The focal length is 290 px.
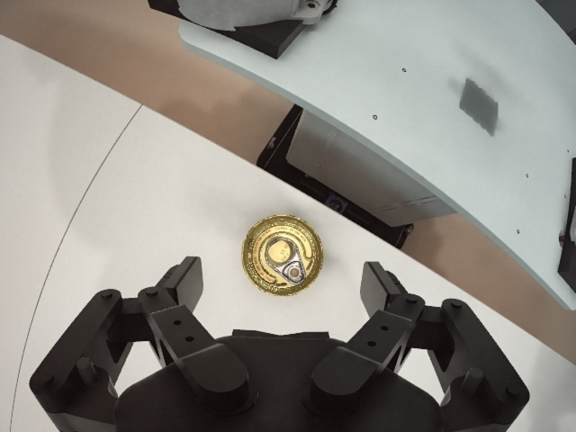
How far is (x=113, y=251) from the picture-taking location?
0.202m

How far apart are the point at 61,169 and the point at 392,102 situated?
32.5 cm

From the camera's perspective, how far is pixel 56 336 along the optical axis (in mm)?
182

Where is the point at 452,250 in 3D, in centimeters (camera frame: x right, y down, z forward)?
(69.0, 14.6, 106.9)

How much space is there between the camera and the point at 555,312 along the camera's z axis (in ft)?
3.703

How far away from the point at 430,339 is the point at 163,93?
1190mm

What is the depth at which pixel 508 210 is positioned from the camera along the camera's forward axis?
265 mm

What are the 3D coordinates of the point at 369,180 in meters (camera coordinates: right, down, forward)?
(0.197, -0.086, 0.673)

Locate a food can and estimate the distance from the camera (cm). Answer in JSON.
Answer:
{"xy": [279, 271], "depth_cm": 18.1}

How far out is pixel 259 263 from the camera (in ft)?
0.600

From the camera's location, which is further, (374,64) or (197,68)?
(197,68)

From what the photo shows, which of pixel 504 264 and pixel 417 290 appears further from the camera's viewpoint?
pixel 504 264

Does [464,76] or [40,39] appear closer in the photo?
[464,76]

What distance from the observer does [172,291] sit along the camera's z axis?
0.355ft

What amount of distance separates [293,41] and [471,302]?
1.039 ft

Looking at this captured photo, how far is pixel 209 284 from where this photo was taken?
0.686 feet

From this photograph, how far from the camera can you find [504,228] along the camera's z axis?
0.261 meters

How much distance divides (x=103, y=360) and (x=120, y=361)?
0.045 feet
